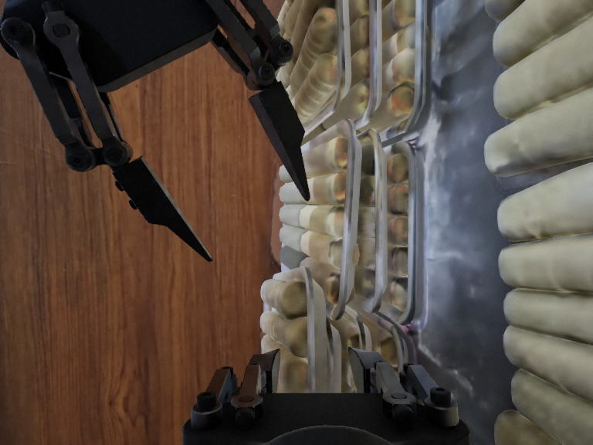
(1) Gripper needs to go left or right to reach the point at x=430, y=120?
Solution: right
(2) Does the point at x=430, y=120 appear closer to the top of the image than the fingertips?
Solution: yes
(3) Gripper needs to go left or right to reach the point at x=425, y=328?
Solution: right
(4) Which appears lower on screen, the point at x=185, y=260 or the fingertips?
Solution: the fingertips
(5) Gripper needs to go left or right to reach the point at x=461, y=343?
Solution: right
